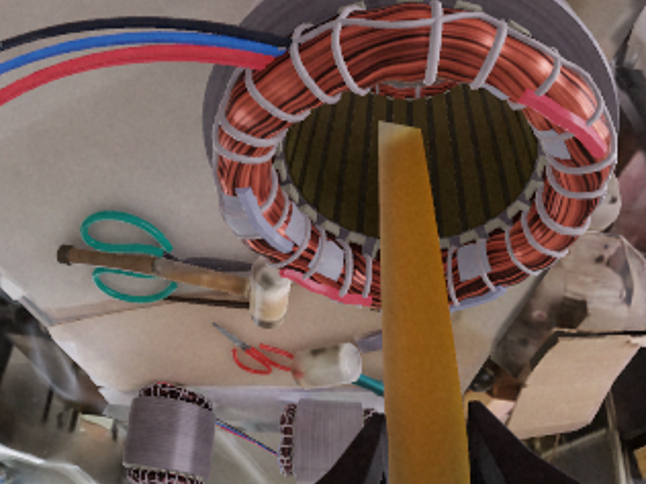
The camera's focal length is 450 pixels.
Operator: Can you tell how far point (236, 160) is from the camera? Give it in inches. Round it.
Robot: 5in.
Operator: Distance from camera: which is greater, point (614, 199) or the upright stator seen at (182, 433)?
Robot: Point (614, 199).
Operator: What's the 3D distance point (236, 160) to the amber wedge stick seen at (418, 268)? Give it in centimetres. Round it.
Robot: 6cm.
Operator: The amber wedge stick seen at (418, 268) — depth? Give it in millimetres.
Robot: 132mm.
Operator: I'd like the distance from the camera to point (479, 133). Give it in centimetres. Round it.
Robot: 20cm.
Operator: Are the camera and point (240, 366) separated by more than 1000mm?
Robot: No.
